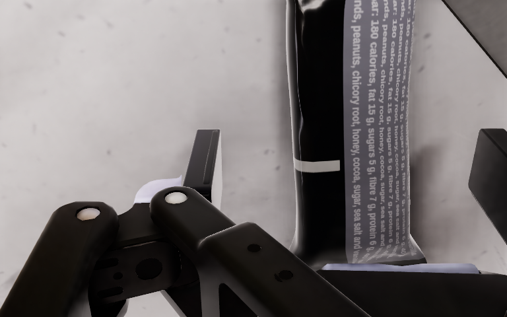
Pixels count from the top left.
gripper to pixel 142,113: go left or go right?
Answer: Left
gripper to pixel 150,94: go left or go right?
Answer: Left
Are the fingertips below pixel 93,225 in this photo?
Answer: No
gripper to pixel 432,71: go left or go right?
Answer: Right
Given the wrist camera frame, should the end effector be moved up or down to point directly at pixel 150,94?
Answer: Up
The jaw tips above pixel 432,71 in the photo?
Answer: No
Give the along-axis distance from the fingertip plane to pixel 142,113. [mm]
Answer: ~18mm
